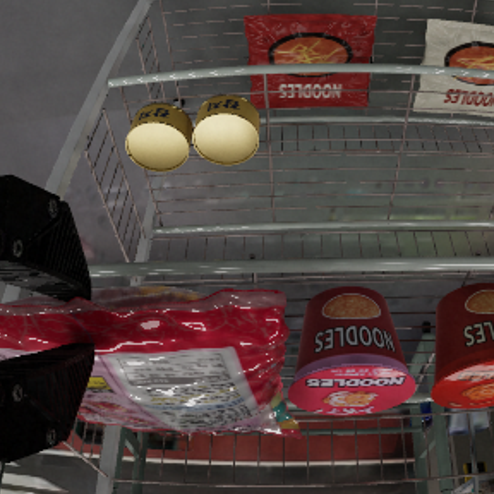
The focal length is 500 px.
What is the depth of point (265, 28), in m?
0.672
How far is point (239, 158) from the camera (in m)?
0.560
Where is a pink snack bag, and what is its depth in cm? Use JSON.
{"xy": [216, 383], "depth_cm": 21.6}
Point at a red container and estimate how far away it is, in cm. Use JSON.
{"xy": [342, 376], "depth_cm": 32.7}
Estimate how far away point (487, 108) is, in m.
0.771
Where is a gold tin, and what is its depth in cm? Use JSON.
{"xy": [223, 127], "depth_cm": 52.1}
